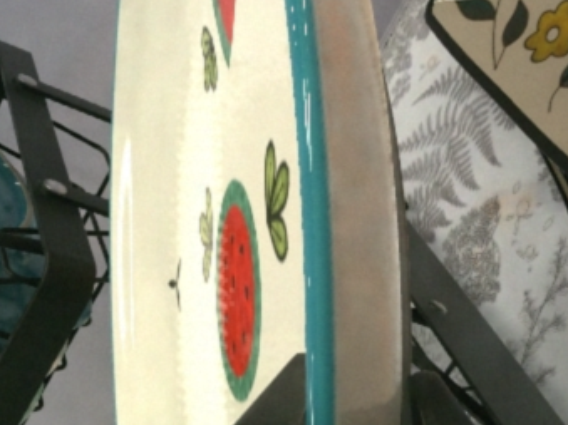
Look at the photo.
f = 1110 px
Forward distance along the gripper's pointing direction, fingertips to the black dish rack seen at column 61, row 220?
0.173 m
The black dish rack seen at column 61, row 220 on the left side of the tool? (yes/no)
yes
